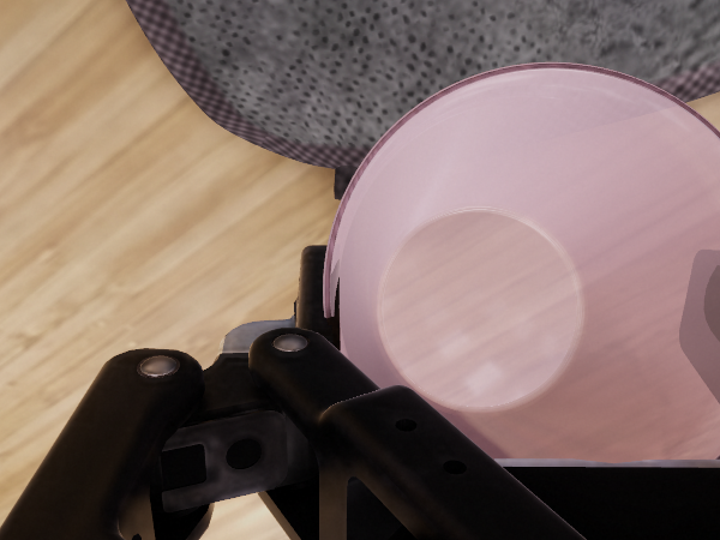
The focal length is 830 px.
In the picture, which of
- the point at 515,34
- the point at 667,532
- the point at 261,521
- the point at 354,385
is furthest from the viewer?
the point at 261,521

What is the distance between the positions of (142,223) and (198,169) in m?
0.025

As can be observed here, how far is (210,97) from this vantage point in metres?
0.208

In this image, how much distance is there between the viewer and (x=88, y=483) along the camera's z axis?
0.092m

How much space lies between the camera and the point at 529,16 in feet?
0.658

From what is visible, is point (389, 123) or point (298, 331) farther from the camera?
point (389, 123)

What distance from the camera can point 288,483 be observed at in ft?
0.406

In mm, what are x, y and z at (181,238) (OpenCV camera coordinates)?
(-52, -9, 241)

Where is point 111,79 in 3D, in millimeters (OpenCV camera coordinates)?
(-61, -47, 206)

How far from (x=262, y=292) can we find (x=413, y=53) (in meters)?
0.091

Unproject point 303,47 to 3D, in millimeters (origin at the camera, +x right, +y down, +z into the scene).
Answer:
(-14, -53, 202)

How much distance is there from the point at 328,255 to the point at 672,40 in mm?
122

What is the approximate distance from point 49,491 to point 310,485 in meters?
0.045

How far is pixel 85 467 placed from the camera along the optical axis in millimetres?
94

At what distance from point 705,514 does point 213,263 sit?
7.06 inches

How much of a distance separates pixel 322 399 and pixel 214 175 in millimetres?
133

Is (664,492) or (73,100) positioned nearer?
(664,492)

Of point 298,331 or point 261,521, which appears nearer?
point 298,331

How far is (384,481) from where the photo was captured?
89 millimetres

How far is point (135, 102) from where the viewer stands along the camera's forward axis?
0.692 feet

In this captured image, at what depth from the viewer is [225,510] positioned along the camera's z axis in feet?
1.108

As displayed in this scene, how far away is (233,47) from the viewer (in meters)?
0.200

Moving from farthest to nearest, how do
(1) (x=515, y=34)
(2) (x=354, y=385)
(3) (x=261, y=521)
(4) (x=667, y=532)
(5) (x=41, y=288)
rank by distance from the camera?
(3) (x=261, y=521) → (5) (x=41, y=288) → (1) (x=515, y=34) → (2) (x=354, y=385) → (4) (x=667, y=532)
